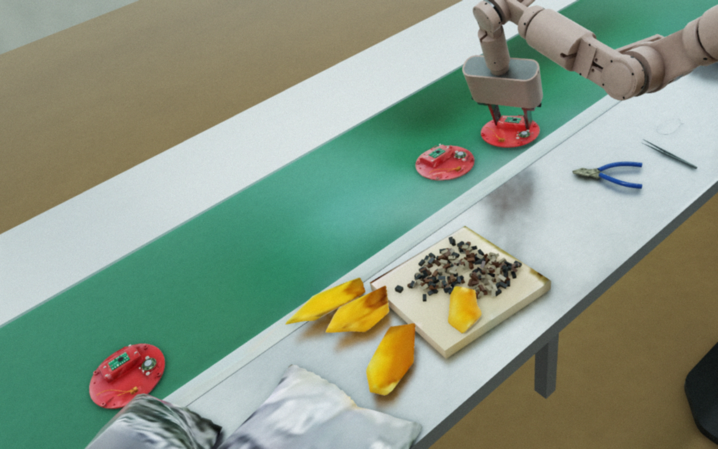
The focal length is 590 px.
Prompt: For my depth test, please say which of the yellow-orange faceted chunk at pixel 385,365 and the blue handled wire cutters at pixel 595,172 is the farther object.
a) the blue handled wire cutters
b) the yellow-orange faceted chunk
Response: a)

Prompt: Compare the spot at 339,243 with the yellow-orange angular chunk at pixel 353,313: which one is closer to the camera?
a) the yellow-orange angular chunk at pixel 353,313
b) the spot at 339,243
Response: a)

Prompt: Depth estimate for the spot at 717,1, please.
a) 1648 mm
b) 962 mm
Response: a)

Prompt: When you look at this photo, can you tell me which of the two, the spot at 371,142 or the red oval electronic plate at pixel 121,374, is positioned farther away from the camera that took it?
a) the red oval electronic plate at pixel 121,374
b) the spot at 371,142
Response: b)

